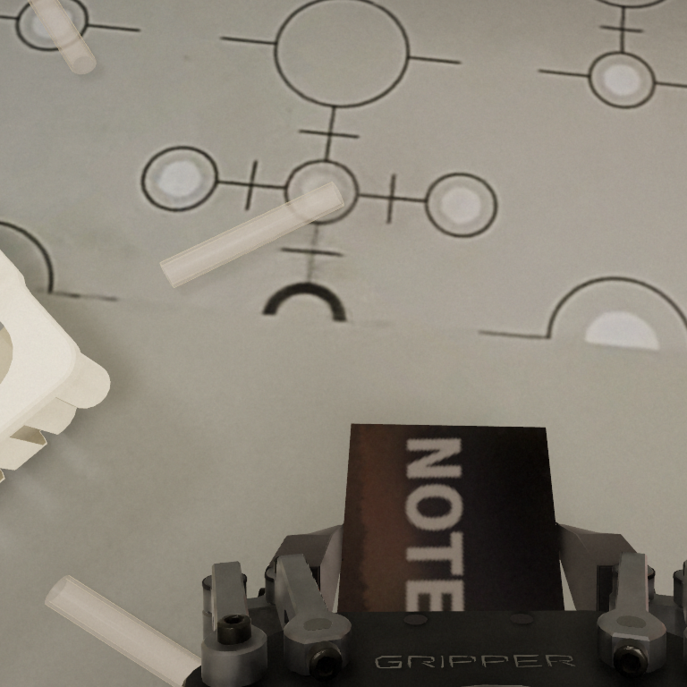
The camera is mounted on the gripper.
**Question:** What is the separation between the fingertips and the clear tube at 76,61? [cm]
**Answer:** 30.4cm

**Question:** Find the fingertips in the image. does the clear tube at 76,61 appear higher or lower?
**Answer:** higher

